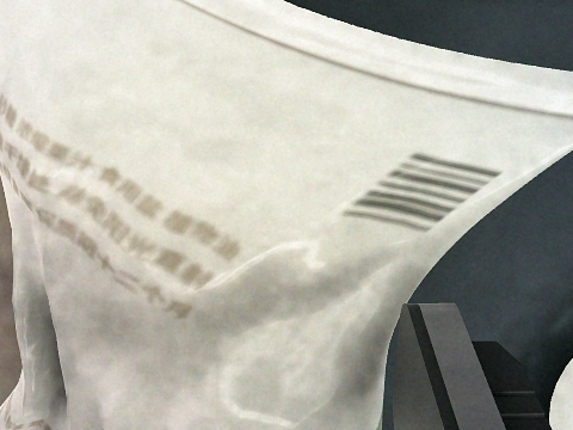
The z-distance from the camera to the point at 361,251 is 12cm.
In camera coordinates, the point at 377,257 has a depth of 12cm.
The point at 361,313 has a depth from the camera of 13cm.
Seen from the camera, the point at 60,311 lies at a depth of 13cm.
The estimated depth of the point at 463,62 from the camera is 13cm.
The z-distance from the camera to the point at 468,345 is 11cm.
